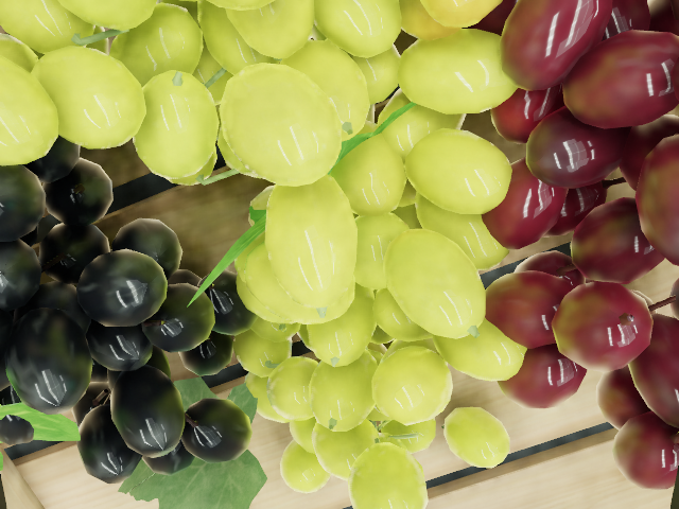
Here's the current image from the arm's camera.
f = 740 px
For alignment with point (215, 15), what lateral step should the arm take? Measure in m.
Left 0.027 m.

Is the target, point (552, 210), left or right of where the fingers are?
Right.

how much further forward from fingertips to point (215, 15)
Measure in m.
~0.092 m.

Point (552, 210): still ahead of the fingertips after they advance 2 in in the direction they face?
Yes.

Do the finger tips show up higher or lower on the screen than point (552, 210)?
Lower.

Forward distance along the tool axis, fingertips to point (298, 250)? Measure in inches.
~2.1 in.

